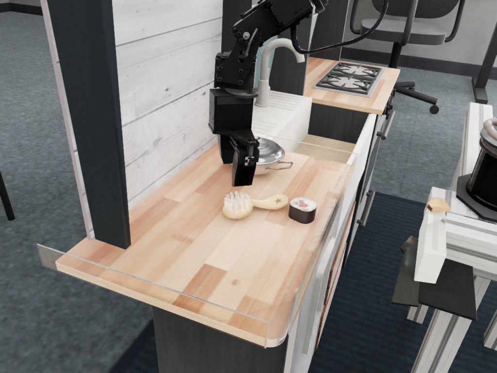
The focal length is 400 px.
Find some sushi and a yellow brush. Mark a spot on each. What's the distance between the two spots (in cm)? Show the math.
Sushi: at (298, 206), depth ≈ 52.1 cm
Yellow brush: at (236, 208), depth ≈ 51.8 cm
Gap across the image ≈ 8.0 cm
Depth gap = 52.1 − 51.8 = 0.3 cm
Total distance = √(gap across the image² + depth gap²) = √(8.0² + 0.3²) = 8.0 cm
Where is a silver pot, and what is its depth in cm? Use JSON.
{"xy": [258, 169], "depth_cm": 60.8}
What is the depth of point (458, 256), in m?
0.46
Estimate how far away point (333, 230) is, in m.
0.65
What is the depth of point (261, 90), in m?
0.88
